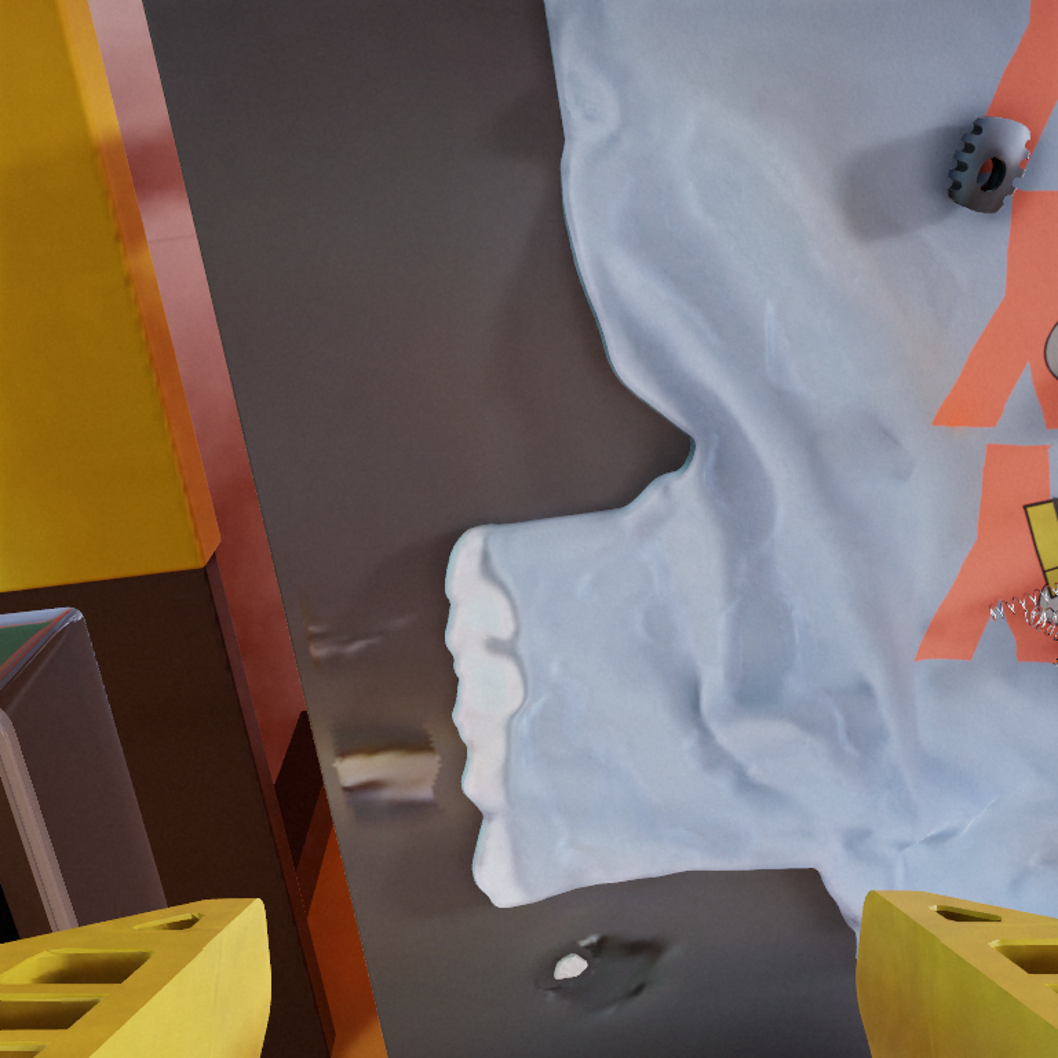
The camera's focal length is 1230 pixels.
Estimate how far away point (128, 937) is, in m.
0.117
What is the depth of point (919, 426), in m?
0.314
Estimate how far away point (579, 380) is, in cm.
31.2
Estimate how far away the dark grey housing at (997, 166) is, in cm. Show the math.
Real size ≈ 1.7 cm
Edges: (953, 152), (1023, 175)
Size in pixels = √((1023 - 953)² + (175 - 152)²) = 74 px
Depth = focal length × real size / size in pixels = 1230 × 1.7 / 74 = 28.3 cm
